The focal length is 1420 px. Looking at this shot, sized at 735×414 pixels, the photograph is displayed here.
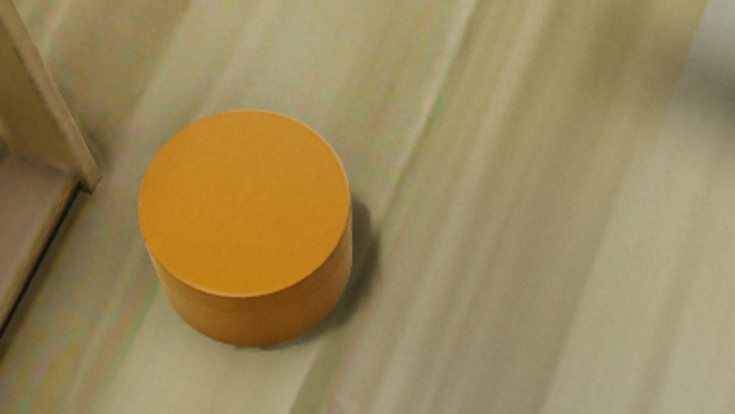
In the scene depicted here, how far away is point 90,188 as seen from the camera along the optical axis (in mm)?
389

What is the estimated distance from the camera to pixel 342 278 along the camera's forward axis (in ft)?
1.21

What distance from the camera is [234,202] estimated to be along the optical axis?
1.150 feet

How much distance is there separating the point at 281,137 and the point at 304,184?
1.5 cm

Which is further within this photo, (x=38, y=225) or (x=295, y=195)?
(x=38, y=225)

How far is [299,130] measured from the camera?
0.36 metres

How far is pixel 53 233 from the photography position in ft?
1.24

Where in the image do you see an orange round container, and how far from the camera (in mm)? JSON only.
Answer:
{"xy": [335, 285], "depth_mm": 363}

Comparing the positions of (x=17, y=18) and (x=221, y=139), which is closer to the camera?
(x=17, y=18)

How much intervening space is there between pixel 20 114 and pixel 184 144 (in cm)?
4.2

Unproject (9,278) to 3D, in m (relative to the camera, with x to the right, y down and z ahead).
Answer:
(-0.091, 0.018, 0.369)

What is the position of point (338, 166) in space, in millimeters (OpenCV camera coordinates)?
(-7, -10, 355)

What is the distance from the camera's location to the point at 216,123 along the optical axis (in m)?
0.36

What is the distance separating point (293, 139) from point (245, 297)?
0.144 ft

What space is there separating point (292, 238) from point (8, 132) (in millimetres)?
84

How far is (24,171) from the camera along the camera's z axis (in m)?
0.38

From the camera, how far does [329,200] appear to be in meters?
0.35

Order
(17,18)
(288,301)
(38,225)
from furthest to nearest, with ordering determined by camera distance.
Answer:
(38,225)
(288,301)
(17,18)
